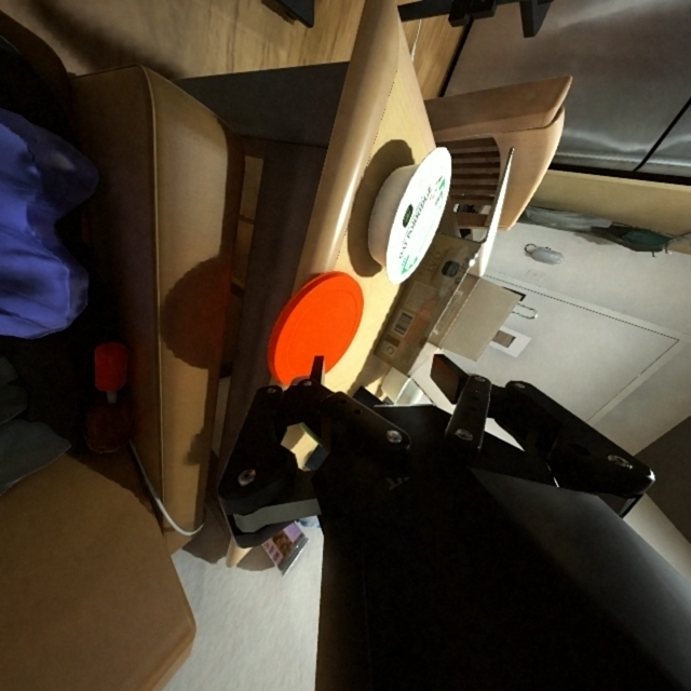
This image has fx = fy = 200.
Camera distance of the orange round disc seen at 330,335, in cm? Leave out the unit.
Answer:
26.9
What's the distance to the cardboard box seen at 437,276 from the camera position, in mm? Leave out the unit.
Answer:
386
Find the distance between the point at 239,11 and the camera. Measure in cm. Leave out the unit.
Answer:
56.6
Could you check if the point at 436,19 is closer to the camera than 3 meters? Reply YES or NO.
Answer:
YES.
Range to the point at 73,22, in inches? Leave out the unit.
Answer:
16.3
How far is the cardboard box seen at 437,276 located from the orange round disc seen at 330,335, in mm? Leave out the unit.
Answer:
255
